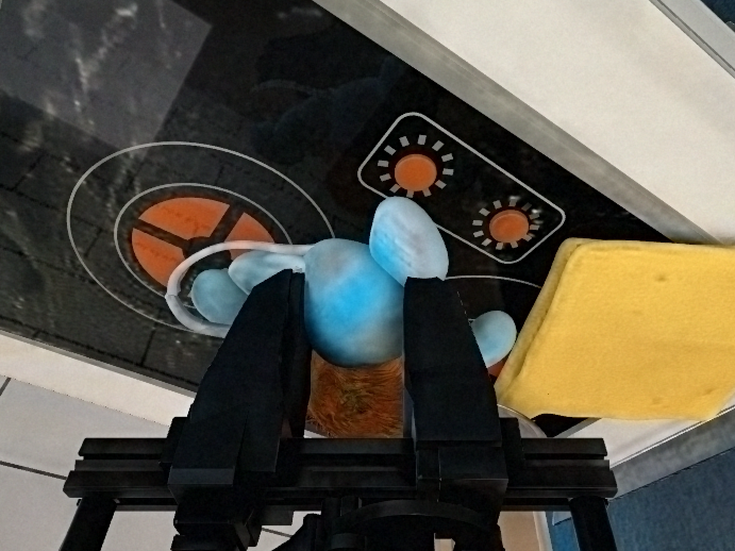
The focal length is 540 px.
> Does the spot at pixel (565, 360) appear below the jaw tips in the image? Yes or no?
Yes.
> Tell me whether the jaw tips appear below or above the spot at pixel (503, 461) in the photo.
Above.
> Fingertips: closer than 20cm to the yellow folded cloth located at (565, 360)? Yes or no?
Yes.
